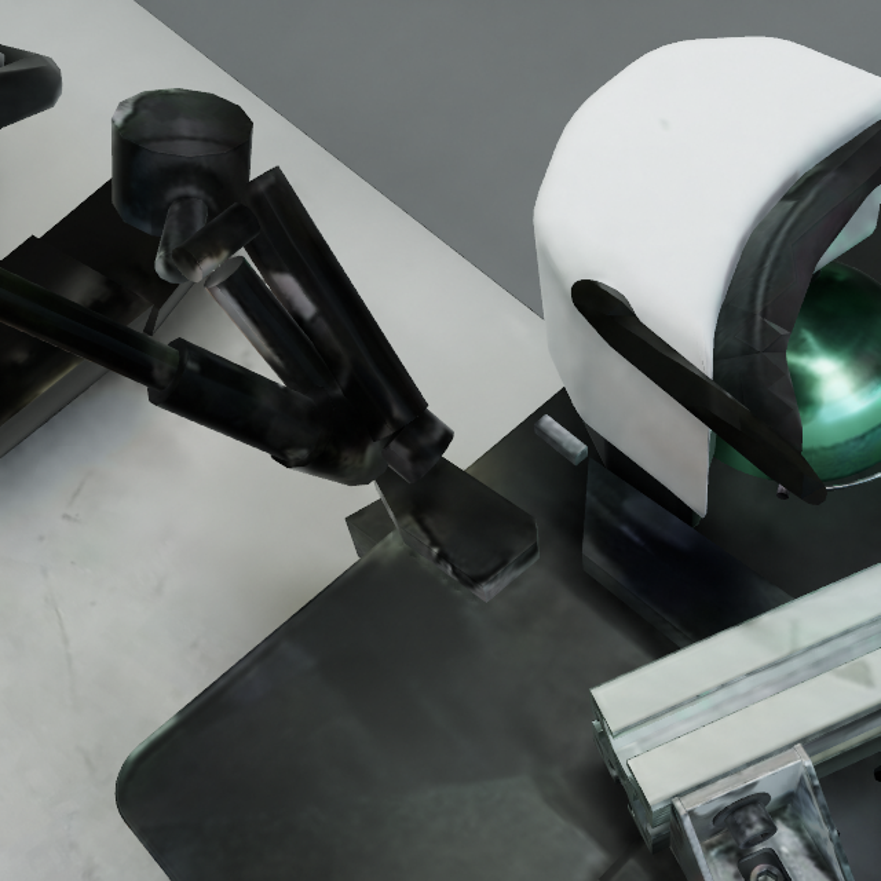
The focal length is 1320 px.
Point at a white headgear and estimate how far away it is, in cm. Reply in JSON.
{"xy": [650, 252], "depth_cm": 39.1}
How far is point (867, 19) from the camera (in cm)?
163.9
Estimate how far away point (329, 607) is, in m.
0.470
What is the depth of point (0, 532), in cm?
137.4
